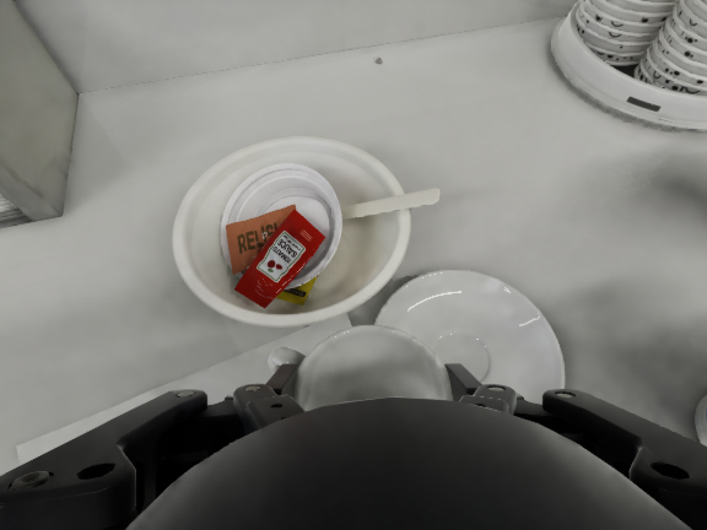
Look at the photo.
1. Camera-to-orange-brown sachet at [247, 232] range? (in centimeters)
The orange-brown sachet at [247, 232] sits about 27.9 cm away.
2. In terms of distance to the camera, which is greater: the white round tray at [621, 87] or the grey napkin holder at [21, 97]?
Looks like the white round tray.
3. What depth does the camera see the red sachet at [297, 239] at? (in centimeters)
Somewhere near 26.8 cm.
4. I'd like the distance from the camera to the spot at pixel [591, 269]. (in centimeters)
Its depth is about 29.5 cm.
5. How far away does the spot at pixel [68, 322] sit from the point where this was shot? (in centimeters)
Around 27.8 cm.
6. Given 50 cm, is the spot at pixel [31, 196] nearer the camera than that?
yes
